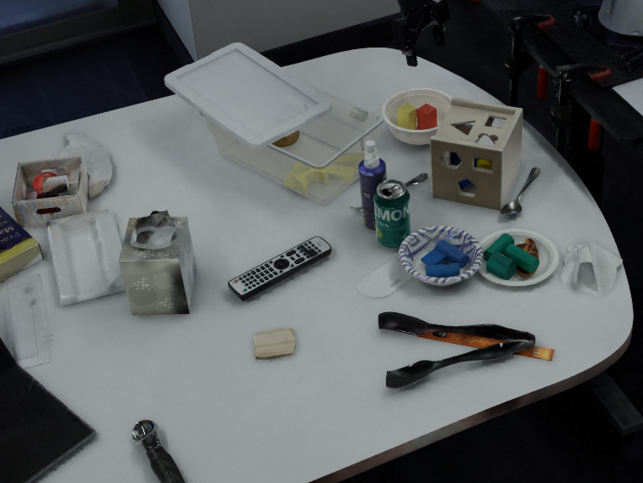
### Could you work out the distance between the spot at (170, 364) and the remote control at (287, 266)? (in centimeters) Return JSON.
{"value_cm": 29}

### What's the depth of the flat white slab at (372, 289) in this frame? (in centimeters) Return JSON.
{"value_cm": 229}

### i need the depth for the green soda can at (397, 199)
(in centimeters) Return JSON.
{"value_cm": 229}

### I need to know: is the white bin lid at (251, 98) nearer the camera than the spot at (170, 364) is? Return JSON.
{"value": false}

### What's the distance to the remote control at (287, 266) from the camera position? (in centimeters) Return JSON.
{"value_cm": 232}

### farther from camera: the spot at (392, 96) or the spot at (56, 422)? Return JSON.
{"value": "spot at (392, 96)"}

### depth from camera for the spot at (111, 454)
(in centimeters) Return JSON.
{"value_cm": 205}

